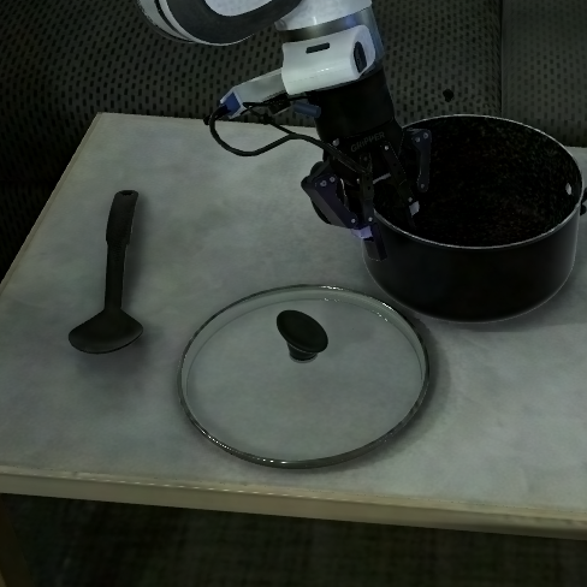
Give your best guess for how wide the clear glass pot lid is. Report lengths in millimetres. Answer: 233 millimetres
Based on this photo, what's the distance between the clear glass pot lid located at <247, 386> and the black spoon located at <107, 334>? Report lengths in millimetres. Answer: 178 millimetres
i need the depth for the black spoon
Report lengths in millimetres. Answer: 1128 millimetres
